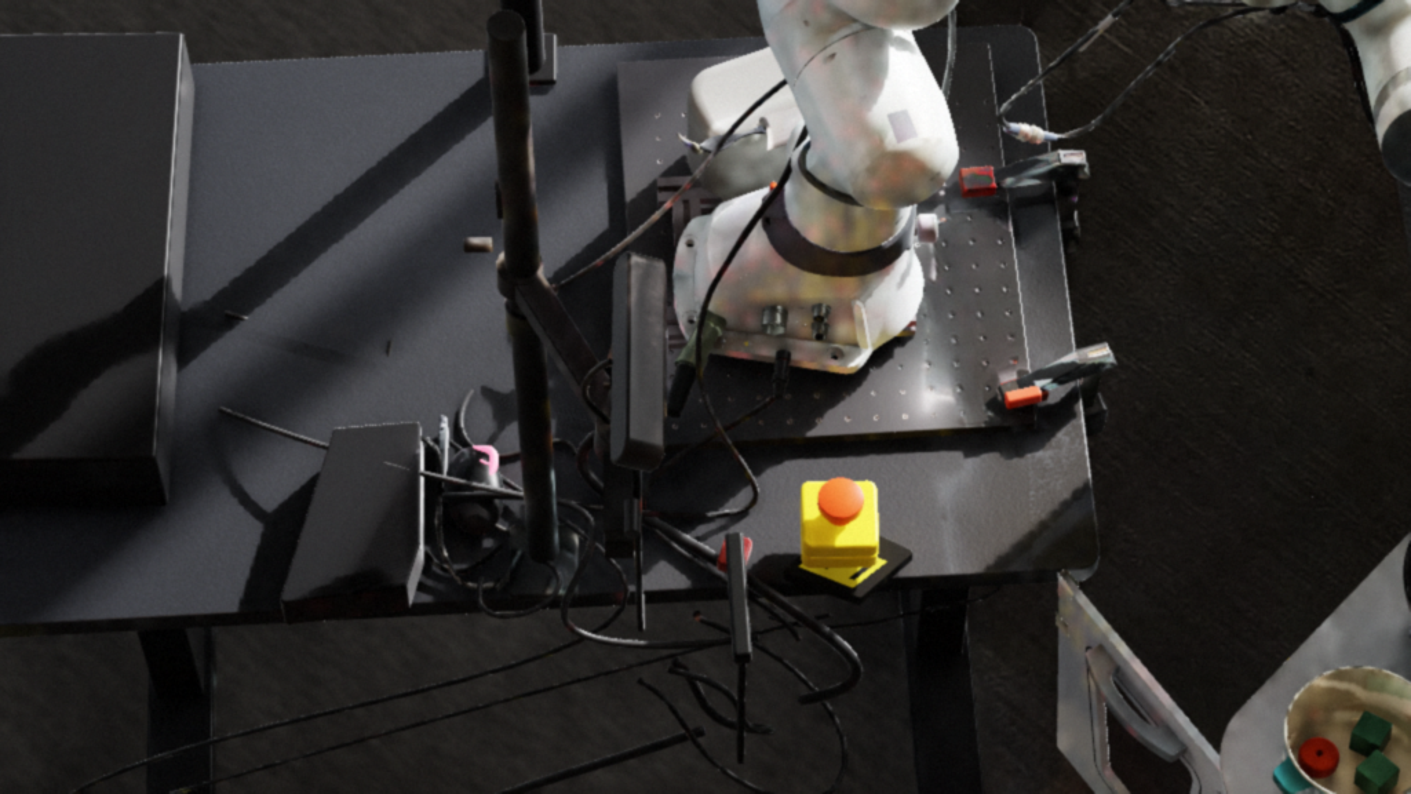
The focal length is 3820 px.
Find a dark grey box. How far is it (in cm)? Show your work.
Pixel: (353, 542)
Edge pixels: (351, 427), (351, 616)
Apparent span = 616 - 427 = 189 px
Physical span ~ 17.1 cm
Distance from the camera = focal length * physical span / apparent span = 3820 * 17.1 / 189 = 345.6 cm
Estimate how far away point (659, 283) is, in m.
2.804
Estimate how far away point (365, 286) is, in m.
3.481
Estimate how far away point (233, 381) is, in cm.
343.2
